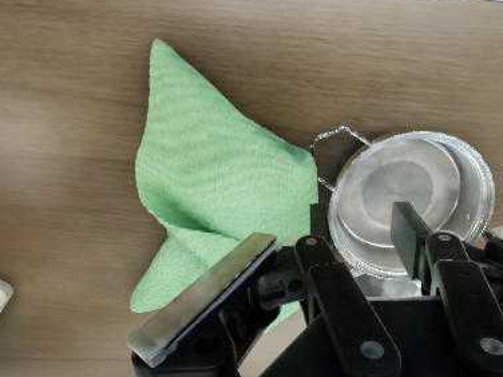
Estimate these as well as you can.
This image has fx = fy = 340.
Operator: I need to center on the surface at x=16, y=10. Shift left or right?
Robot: left
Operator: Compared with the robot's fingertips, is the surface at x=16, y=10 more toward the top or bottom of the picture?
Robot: top
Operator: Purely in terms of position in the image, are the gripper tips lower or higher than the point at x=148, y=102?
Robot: lower
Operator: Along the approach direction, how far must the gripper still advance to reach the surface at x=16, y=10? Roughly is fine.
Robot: 6cm
